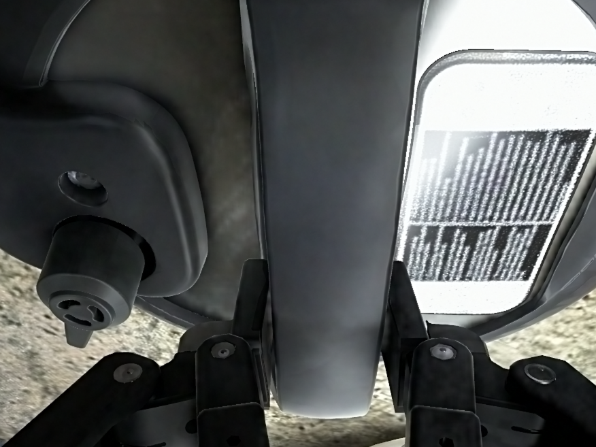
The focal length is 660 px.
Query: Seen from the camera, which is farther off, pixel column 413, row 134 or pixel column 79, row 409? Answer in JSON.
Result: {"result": "pixel column 413, row 134"}
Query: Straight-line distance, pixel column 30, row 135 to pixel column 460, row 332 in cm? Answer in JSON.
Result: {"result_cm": 12.0}
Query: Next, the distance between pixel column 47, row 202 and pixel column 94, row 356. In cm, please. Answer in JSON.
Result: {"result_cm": 30.2}
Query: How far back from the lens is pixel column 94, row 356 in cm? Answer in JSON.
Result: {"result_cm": 46.7}
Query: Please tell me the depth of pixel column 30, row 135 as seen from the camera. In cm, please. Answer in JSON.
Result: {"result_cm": 17.3}
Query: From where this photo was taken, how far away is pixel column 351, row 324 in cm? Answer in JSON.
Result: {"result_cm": 15.2}
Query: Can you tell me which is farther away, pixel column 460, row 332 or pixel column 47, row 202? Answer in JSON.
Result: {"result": "pixel column 47, row 202"}
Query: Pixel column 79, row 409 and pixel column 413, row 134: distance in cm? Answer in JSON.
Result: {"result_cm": 10.5}
